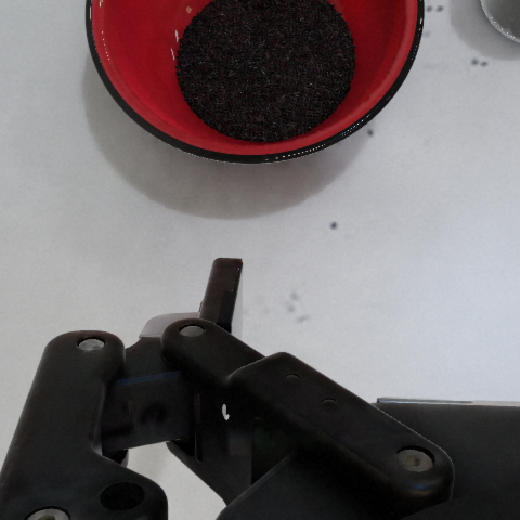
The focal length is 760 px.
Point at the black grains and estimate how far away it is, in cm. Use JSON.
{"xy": [260, 80], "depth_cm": 39.4}
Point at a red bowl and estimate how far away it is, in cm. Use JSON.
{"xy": [147, 83], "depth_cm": 37.9}
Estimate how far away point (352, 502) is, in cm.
10.9
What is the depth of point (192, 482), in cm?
35.8
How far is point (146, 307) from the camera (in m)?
0.379
